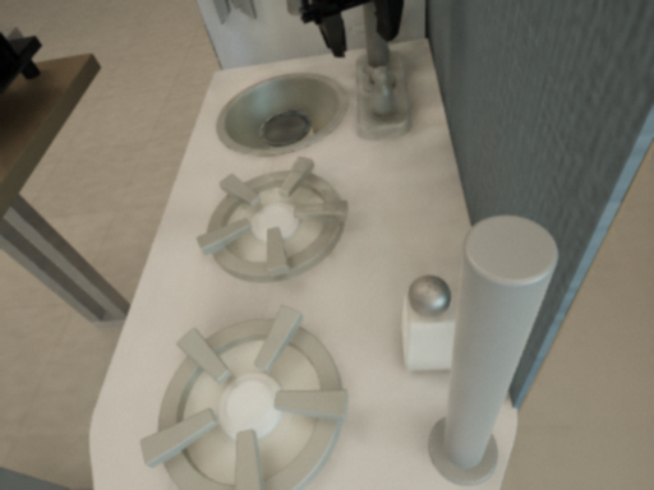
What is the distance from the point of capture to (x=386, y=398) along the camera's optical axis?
29.8 centimetres

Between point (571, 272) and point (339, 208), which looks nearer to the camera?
point (571, 272)

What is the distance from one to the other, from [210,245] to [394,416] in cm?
20.7

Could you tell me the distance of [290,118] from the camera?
22.06 inches

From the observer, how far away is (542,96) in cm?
18.0

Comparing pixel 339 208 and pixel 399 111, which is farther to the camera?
pixel 399 111

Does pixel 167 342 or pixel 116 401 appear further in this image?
pixel 167 342

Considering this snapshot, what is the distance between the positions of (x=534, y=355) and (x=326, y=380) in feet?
0.450

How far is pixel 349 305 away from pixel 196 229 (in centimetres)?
18.0

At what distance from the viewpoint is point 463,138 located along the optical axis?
37.7 cm

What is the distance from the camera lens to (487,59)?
26.7 cm

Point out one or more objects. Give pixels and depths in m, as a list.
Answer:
- sink bowl (247, 139): 0.573 m
- tap handle (381, 86): 0.445 m
- white shaker (424, 347): 0.282 m

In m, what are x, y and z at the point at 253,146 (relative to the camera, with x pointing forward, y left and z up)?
(0.575, 0.096, 0.129)

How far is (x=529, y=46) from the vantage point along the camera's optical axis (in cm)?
19.0

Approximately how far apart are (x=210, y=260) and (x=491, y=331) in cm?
31.7

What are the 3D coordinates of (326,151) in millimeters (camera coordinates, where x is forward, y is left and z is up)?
(471, 1, 101)

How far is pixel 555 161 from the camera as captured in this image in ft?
0.566

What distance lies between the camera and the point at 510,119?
229 mm
